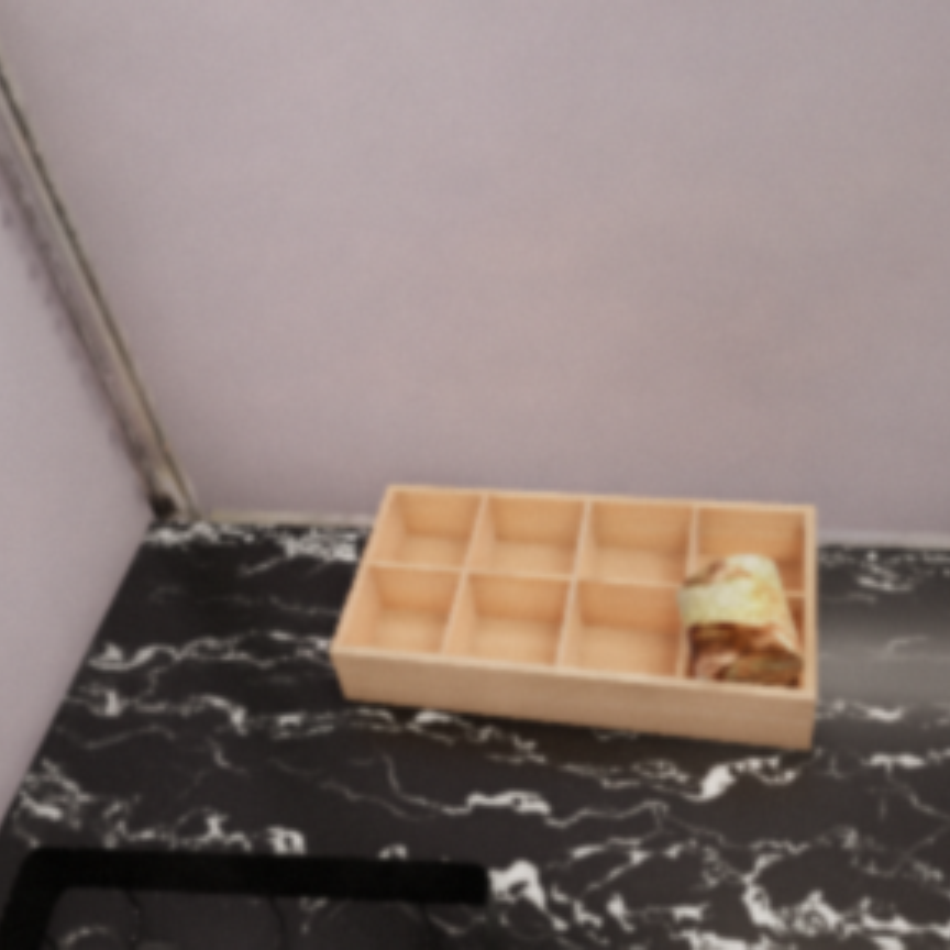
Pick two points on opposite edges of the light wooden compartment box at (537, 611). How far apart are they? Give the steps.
Physical span ≈ 31.4 cm
Edge pixels: (347, 601), (813, 627)
Apparent span = √((813 - 347)² + (627 - 601)²) = 467 px
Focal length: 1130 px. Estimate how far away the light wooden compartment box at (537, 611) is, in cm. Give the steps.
Distance = focal length · physical span / apparent span = 1130 · 31.4 / 467 = 76.0 cm
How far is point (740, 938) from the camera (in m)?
0.627
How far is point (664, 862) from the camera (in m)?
0.666
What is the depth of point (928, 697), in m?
0.712
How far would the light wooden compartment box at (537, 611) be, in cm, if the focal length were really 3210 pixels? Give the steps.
Distance = focal length · physical span / apparent span = 3210 · 31.4 / 467 = 215.8 cm
